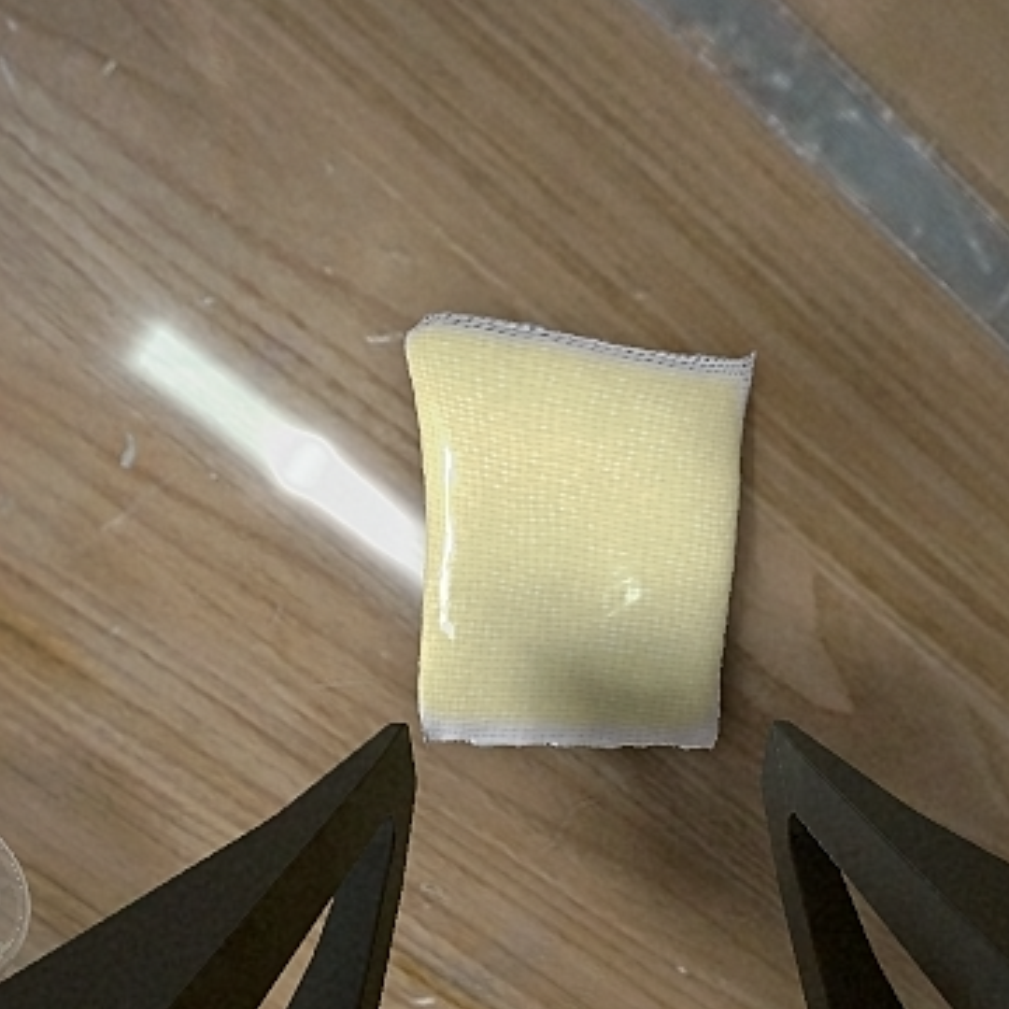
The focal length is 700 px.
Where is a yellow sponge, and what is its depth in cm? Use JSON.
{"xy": [531, 598], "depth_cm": 15.9}
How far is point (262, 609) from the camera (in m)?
0.181
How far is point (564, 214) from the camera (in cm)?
16.4
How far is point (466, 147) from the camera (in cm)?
16.1
